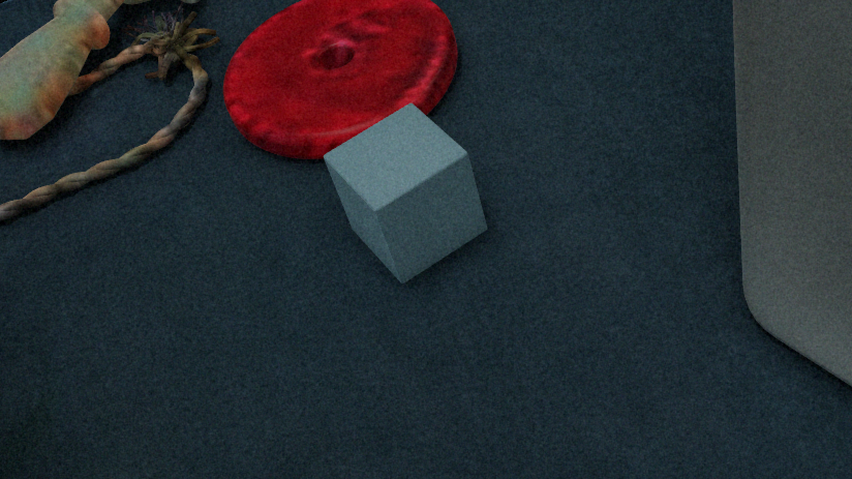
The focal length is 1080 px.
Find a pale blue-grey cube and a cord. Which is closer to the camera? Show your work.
Pale blue-grey cube: pixel (432, 209), depth ≈ 34.9 cm
Cord: pixel (165, 39), depth ≈ 46.7 cm
Depths: 34.9 < 46.7
Closer to the camera: pale blue-grey cube
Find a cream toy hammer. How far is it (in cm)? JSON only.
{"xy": [36, 70], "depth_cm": 44.3}
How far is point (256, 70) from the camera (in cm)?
43.4
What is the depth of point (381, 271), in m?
0.369
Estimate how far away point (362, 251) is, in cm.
37.7
